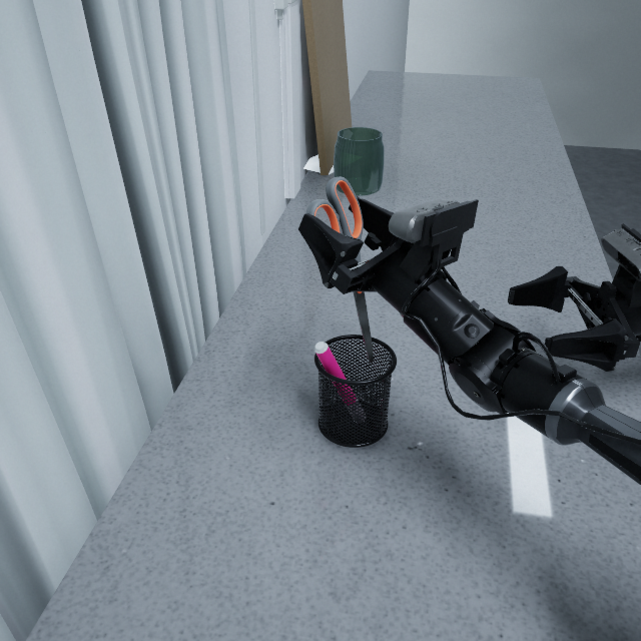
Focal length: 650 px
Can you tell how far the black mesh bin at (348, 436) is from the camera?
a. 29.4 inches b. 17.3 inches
a
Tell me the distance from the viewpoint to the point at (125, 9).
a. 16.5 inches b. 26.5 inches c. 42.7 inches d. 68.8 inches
b
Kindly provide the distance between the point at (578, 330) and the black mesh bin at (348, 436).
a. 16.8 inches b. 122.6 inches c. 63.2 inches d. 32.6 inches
a
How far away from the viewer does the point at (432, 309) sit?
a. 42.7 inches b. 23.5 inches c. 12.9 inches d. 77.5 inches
b
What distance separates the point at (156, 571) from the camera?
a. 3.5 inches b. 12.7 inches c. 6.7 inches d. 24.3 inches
d
